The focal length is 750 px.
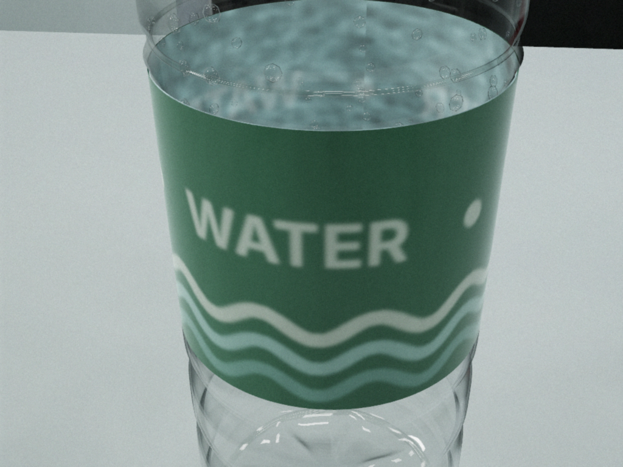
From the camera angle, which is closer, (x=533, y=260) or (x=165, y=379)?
(x=165, y=379)

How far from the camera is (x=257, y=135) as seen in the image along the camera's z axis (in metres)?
0.104

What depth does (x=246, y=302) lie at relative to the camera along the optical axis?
0.402ft

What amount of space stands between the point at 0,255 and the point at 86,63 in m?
0.205

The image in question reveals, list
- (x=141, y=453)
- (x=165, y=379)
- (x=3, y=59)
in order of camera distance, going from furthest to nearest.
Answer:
(x=3, y=59)
(x=165, y=379)
(x=141, y=453)

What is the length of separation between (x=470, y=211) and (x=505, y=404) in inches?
4.67

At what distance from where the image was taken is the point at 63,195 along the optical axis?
0.323 meters

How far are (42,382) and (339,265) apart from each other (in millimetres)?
150

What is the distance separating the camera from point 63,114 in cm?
39.4

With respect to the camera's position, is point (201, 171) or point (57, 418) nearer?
point (201, 171)

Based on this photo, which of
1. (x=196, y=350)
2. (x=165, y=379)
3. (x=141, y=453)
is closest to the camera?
(x=196, y=350)

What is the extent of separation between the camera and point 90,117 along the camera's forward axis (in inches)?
15.39

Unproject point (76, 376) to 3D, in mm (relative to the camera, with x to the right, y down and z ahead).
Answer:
(-73, 44, 231)

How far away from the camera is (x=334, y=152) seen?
0.103 m

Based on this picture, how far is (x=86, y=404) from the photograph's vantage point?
22.1 cm

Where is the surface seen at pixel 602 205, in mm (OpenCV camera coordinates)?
(122, -12, 313)

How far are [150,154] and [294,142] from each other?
26.3cm

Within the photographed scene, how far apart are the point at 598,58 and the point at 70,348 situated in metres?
0.363

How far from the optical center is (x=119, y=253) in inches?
11.26

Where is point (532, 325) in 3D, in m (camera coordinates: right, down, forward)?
(0.074, 0.031, 0.249)

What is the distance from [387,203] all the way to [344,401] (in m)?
0.040

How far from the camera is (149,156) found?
1.158ft

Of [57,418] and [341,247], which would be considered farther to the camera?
[57,418]
